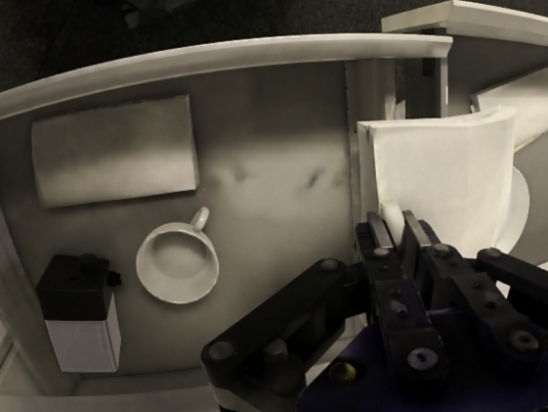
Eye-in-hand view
Input: Estimate the distance between the camera and the white teacup @ (166, 272). Report lengths in centimetres.
Output: 44.3cm
Input: Please tell me the depth of pixel (286, 259) as seen from the camera. Report lengths in centimetres.
Output: 47.7cm
Input: Measured from the camera, is pixel (324, 14) farther than pixel (63, 109)?
Output: yes
Input: Give an estimate of the distance between pixel (75, 212) and the white teacup @ (166, 272). Report lengths in centimetres.
Output: 14.2cm
Input: At what distance from the camera does pixel (66, 300) appear (centimetres)?
Output: 36.5cm
Input: Is it the case that pixel (332, 22) is closer to the camera than pixel (75, 212)?
Output: no
Input: I want to know how far pixel (422, 196) is from the camera. Report lengths in centimetres.
Output: 15.4cm
Input: If you measured straight from pixel (286, 259) to pixel (66, 300) with a ruler, what would you get (centimetres)?
Output: 29.1cm
